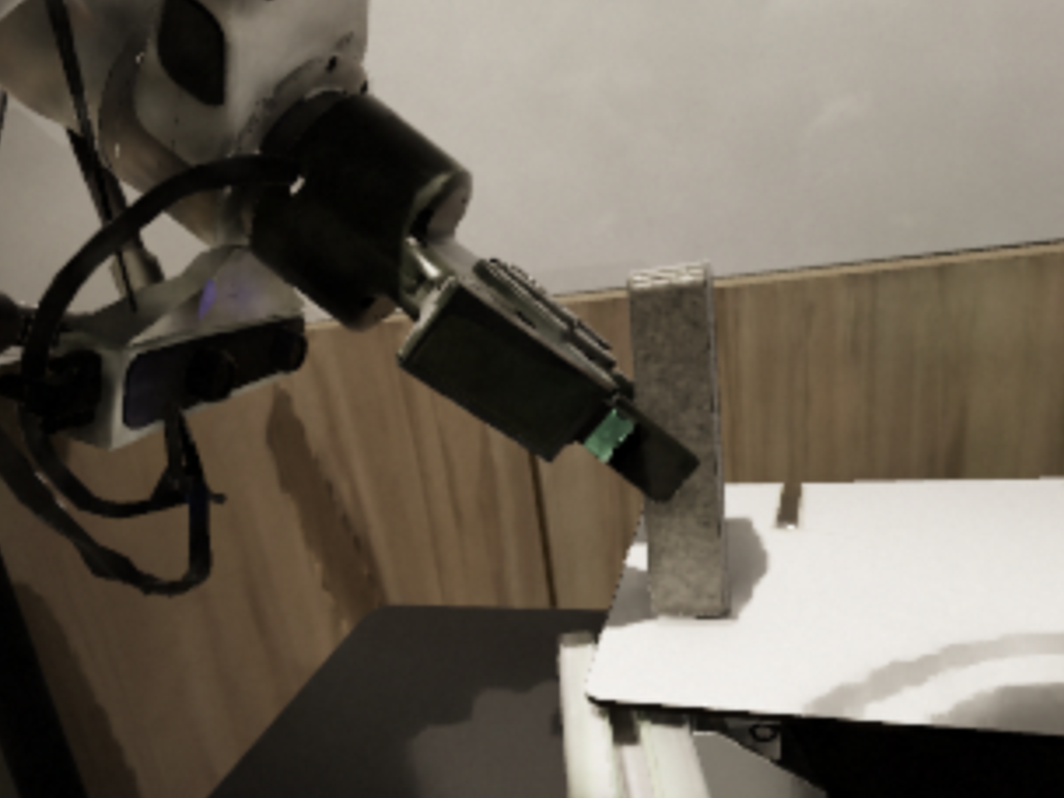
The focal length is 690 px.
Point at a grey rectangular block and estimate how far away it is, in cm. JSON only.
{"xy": [680, 565], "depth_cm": 25.1}
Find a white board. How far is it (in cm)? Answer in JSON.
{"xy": [981, 635], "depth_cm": 22.8}
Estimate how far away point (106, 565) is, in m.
0.157
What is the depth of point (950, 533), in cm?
30.1
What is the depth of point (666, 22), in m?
0.528
